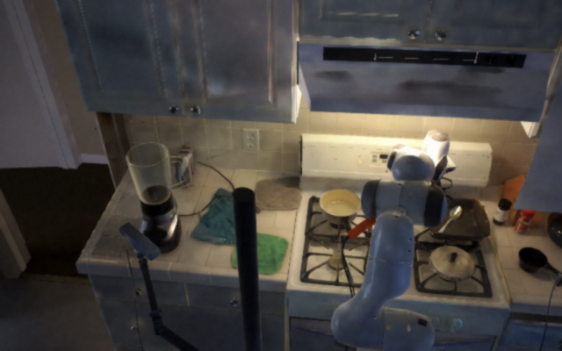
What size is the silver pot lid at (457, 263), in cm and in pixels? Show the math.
Physical span ≈ 15.8 cm
Edge pixels: (429, 263), (475, 263)
Span in the image = 475 - 429 = 46 px
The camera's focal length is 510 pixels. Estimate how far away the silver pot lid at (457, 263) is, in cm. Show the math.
Distance from the camera = focal length * physical span / span in the image = 510 * 15.8 / 46 = 175.2 cm
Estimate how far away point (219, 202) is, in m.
2.113
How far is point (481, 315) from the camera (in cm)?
171.1
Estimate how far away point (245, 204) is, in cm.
74.9
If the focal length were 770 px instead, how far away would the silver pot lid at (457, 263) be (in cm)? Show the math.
Distance from the camera = focal length * physical span / span in the image = 770 * 15.8 / 46 = 264.5 cm
